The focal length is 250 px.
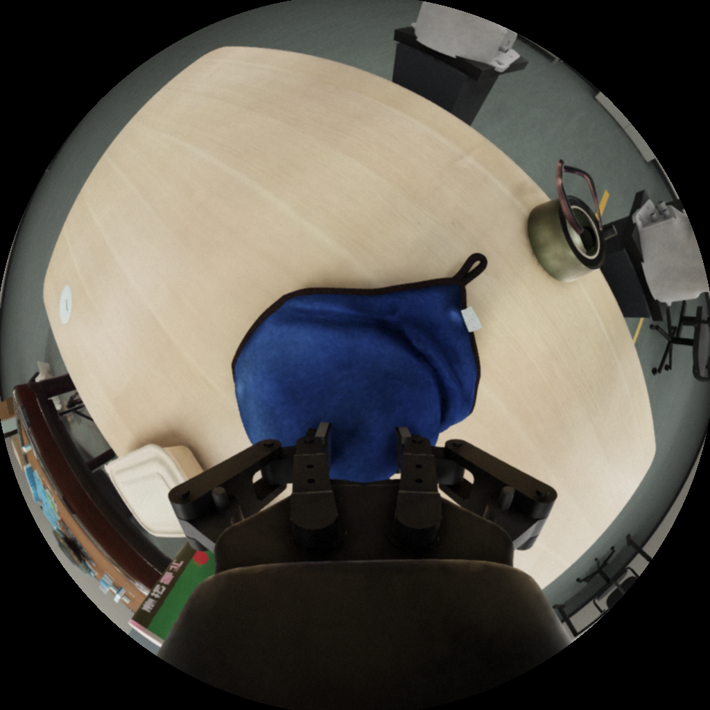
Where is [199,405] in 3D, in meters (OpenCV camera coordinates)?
(-0.172, 0.056, 0.234)

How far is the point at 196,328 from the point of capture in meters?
0.224

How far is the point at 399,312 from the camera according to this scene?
186mm

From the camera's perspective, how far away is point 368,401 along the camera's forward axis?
5.54 inches

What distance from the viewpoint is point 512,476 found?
7.1cm

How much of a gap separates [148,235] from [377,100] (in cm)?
33.2

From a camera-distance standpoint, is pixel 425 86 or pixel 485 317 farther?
pixel 425 86

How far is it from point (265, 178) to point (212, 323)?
0.164m

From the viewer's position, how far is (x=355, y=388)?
0.481 feet

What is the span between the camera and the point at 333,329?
0.575 feet

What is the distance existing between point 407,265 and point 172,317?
255 millimetres

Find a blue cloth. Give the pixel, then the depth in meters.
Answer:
(383,387), 0.146 meters

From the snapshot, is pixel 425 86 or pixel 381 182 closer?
pixel 381 182

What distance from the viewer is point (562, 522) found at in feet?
0.811

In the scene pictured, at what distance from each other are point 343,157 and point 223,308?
0.654ft

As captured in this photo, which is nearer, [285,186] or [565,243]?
[565,243]

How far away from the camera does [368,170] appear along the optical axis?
20.2cm

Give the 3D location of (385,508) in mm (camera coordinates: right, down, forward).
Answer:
(9, 47, 65)

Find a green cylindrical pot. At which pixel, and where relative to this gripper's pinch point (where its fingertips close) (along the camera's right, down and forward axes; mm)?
(559, 221), offset (189, -174, 6)
